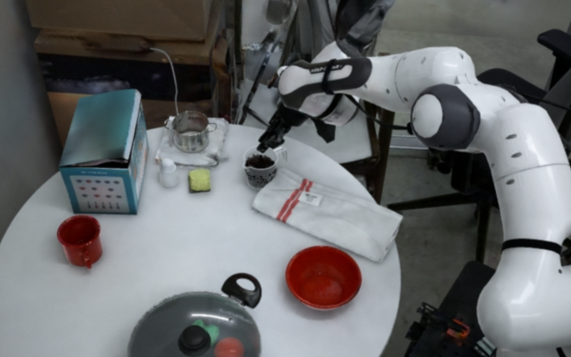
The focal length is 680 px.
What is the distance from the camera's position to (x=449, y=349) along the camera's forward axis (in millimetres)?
1333

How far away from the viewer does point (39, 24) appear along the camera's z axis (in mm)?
2047

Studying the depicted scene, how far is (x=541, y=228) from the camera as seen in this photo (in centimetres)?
95.0

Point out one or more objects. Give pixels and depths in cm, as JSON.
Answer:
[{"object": "red cup", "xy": [84, 250], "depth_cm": 147.1}, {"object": "red bowl", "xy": [330, 269], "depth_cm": 152.3}, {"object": "small steel pot", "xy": [187, 140], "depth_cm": 172.3}, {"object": "white towel", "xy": [279, 203], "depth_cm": 163.4}, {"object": "blue box", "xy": [90, 149], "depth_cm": 151.1}]

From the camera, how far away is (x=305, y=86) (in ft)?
4.395

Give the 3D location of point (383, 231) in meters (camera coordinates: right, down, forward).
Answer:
(0.228, 0.123, 1.597)

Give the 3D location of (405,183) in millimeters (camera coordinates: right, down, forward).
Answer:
(481, 20, 2756)

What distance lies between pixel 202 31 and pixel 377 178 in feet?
2.300

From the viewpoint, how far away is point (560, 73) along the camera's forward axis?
2.370 metres

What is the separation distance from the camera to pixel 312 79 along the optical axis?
1331mm

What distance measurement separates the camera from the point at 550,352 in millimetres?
1020

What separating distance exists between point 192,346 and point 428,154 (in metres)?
1.799

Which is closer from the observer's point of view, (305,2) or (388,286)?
(388,286)

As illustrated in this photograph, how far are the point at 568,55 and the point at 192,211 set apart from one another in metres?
1.398

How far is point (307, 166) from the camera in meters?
1.758

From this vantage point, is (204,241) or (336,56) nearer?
(336,56)

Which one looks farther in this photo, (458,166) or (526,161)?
(458,166)

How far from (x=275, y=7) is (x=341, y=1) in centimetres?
22.1
